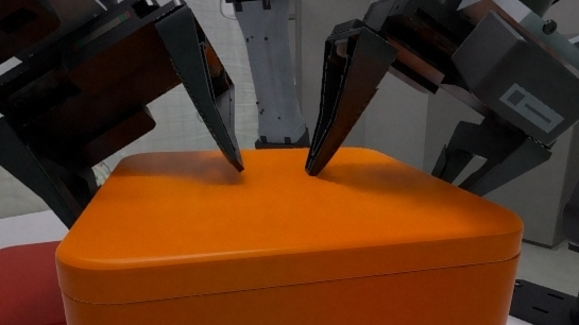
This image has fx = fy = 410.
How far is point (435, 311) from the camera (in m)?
0.16
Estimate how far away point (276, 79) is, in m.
0.56
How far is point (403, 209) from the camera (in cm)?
17.8
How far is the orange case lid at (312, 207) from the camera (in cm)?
18.0
